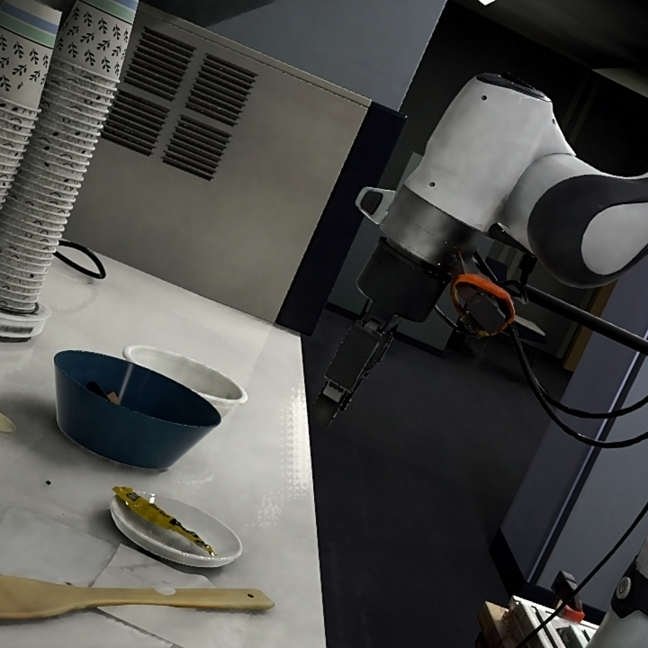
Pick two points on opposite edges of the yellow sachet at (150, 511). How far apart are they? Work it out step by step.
True size ≈ 10.7 cm
Edges: (114, 486), (213, 556)
Size in pixels = √((213 - 114)² + (556 - 486)²) = 121 px
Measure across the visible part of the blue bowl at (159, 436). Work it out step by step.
True size ≈ 14.8 cm
Edges: (54, 384), (198, 442)
Size in pixels = √((198 - 54)² + (442 - 384)²) = 155 px
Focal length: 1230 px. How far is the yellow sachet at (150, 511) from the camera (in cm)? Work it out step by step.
Distance = focal length × true size / size in pixels = 1230 × 10.7 / 121 = 108.8 cm
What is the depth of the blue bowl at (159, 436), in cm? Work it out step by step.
Distance = focal length × true size / size in pixels = 1230 × 14.8 / 155 = 117.4 cm
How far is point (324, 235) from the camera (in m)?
2.235
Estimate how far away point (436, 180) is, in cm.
108.4
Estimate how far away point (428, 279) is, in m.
1.103
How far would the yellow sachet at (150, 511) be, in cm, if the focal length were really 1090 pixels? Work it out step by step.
Distance = focal length × true size / size in pixels = 1090 × 10.7 / 121 = 96.4 cm
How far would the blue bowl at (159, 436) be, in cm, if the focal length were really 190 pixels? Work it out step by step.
Distance = focal length × true size / size in pixels = 190 × 14.8 / 155 = 18.1 cm
